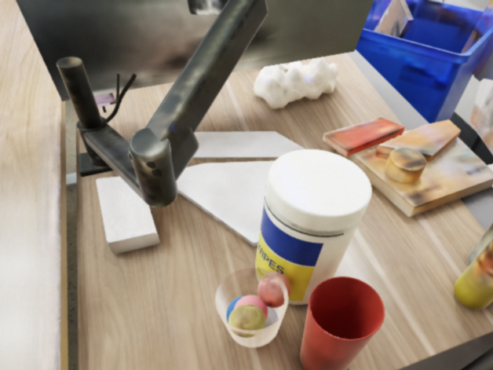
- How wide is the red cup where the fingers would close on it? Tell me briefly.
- 7.9 cm wide.
